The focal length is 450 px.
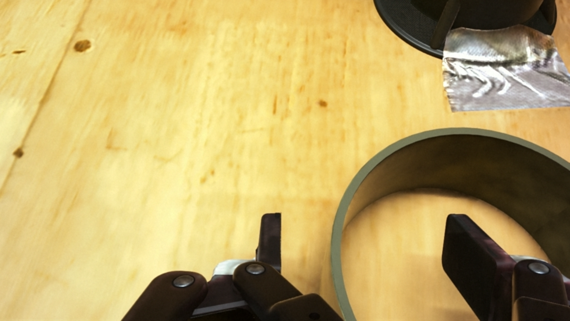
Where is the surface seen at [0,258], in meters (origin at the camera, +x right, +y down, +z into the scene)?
(-0.117, 0.040, 0.186)

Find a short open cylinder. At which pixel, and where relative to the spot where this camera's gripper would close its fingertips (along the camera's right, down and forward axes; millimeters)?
(461,154), offset (42, -29, 11)

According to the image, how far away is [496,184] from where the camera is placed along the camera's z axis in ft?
0.617

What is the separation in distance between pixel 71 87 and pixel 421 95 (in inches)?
7.06

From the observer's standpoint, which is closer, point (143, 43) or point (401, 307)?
point (401, 307)

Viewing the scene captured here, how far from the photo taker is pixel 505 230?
0.640 ft

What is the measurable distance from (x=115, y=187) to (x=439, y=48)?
179mm

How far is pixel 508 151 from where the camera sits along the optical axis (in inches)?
6.67

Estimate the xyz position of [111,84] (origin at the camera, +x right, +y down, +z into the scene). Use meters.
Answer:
(-0.089, -0.039, 0.232)

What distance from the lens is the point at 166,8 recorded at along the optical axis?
0.856ft

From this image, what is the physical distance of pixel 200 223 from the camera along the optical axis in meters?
0.195

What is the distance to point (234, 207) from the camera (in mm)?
199

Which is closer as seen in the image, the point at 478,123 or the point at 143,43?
the point at 478,123

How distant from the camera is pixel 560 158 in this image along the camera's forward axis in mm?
161

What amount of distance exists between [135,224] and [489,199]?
154 mm

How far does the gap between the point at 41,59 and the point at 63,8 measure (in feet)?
0.127

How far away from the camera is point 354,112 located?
0.226 m

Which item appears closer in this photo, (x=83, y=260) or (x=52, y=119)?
(x=83, y=260)
